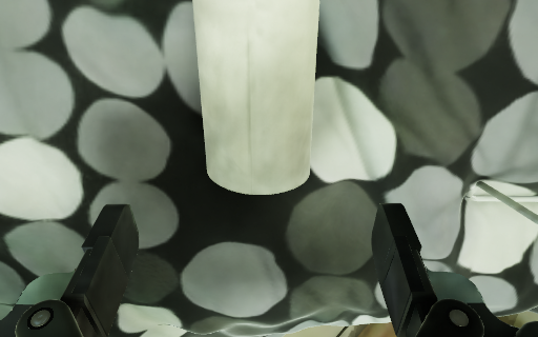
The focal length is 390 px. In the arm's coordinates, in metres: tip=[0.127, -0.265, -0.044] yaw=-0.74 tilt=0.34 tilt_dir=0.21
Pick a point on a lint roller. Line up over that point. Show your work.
Lint roller: pixel (262, 41)
Where the gripper would land: (236, 145)
Gap right in the picture ≈ 0.011 m
Gap up in the picture ≈ 0.050 m
Picture right, in the arm's axes = (cos(yaw), sin(yaw)) = (cos(-0.74), sin(-0.74)) = (0.738, -0.674)
Picture up, in the arm's axes = (-sin(yaw), cos(yaw)) = (0.674, 0.738)
Move = gap right × picture right + gap up × picture up = 0.011 × (0.738, -0.674) + 0.050 × (0.674, 0.738) = (0.042, 0.029) m
Target = tip + move = (0.127, -0.265) + (0.042, 0.029) = (0.169, -0.236) m
Distance to move = √(0.042² + 0.029²) = 0.051 m
Already lined up (within 0.02 m)? 0.051 ≥ 0.02, so no
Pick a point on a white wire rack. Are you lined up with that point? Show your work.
White wire rack: pixel (482, 185)
Where the gripper would land: (236, 145)
Gap right in the picture ≈ 0.216 m
Gap up in the picture ≈ -0.076 m
Picture right, in the arm's axes = (cos(yaw), sin(yaw)) = (cos(-0.74), sin(-0.74)) = (0.738, -0.674)
Picture up, in the arm's axes = (-sin(yaw), cos(yaw)) = (0.674, 0.738)
Move = gap right × picture right + gap up × picture up = 0.216 × (0.738, -0.674) + (-0.076) × (0.674, 0.738) = (0.108, -0.202) m
Target = tip + move = (0.127, -0.265) + (0.108, -0.202) = (0.235, -0.467) m
Distance to move = √(0.108² + (-0.202)²) = 0.229 m
Lined up (within 0.02 m)? 0.229 ≥ 0.02, so no
